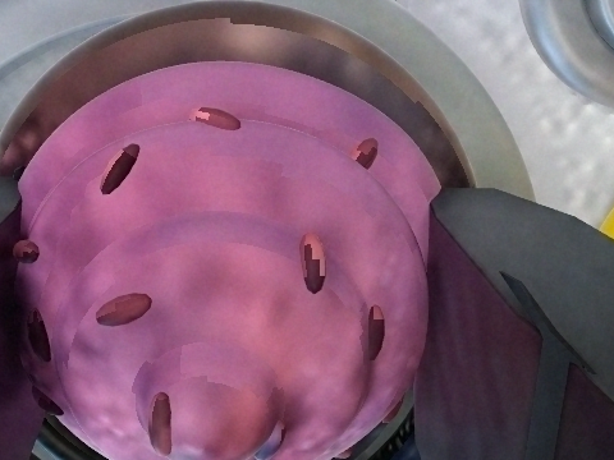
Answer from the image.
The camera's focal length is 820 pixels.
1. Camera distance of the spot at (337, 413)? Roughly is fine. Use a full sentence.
From where the picture was taken, the spot at (337, 413) is about 7 cm away.
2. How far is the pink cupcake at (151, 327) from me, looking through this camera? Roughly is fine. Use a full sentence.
Seen from the camera, the pink cupcake at (151, 327) lies at a depth of 6 cm.
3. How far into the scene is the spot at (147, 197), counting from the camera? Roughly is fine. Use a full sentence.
From the lens, the spot at (147, 197) is about 6 cm away.
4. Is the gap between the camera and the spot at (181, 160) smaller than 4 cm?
no
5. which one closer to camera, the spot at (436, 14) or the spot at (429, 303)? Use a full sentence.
Comparing the spot at (436, 14) and the spot at (429, 303), the smaller distance from the camera belongs to the spot at (429, 303).
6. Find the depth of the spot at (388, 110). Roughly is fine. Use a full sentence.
The spot at (388, 110) lies at roughly 8 cm from the camera.
